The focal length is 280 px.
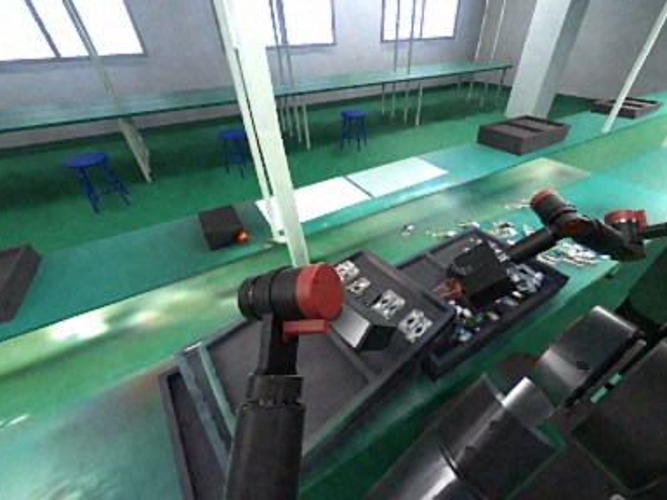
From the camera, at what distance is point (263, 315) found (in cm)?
27.5

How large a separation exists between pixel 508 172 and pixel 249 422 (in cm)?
153.2

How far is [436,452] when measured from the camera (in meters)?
0.176

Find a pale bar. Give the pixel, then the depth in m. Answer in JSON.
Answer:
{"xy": [278, 165], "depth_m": 0.513}

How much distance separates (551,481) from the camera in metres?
0.680

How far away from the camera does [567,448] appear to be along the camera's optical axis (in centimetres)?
72.8

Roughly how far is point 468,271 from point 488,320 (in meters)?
0.139

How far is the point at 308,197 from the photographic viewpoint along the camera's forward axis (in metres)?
1.228

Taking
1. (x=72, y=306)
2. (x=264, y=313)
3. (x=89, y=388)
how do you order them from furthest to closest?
1. (x=72, y=306)
2. (x=89, y=388)
3. (x=264, y=313)

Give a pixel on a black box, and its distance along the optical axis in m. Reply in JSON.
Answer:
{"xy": [230, 226], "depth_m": 0.953}

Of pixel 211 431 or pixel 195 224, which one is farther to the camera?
pixel 195 224

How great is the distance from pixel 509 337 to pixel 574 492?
441 millimetres

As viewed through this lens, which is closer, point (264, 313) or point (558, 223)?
point (264, 313)

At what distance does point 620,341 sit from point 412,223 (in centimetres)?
93.2

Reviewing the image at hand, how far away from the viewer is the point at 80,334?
2.482ft

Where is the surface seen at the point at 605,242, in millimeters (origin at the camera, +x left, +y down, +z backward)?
(-571, -16, -547)

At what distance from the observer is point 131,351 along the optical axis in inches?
27.67

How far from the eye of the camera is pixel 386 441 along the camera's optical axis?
1.054 metres

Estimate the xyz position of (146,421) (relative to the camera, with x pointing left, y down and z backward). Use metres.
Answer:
(0.351, 0.326, -0.570)
